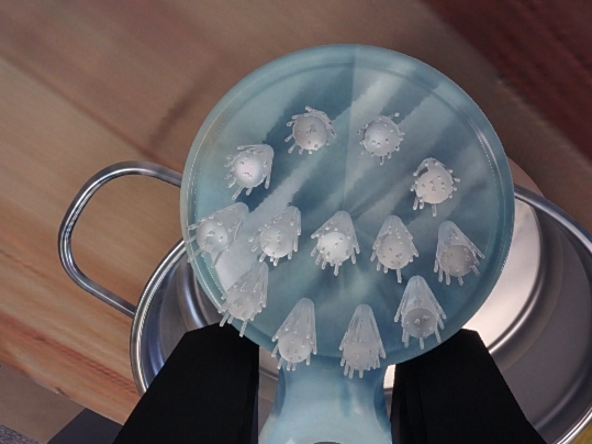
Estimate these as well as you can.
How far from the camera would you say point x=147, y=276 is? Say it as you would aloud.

Seventeen centimetres

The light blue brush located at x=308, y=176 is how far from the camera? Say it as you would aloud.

Nine centimetres

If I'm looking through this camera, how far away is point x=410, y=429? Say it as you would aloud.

Nine centimetres

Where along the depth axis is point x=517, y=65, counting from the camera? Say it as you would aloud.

Fourteen centimetres

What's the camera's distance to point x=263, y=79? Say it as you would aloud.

Nine centimetres

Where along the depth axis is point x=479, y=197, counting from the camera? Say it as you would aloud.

Nine centimetres

